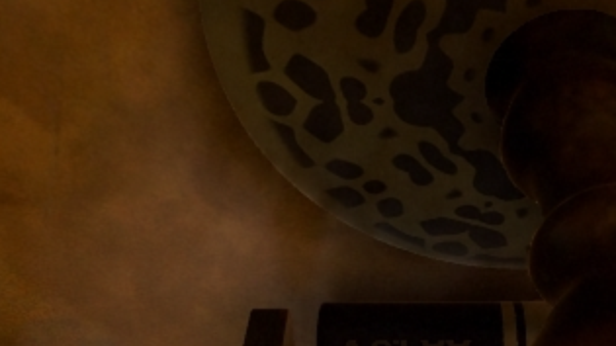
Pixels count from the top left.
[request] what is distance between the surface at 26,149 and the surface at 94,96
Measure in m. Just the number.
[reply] 0.018
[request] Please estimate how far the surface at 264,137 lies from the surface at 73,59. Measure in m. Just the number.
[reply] 0.031
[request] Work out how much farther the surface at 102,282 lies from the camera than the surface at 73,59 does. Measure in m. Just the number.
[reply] 0.032
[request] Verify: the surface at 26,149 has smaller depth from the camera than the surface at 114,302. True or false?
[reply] true
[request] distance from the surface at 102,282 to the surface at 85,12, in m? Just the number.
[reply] 0.058
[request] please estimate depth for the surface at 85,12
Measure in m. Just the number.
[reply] 0.110
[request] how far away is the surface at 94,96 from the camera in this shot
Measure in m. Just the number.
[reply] 0.119
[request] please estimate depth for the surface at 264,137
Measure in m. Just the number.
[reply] 0.111
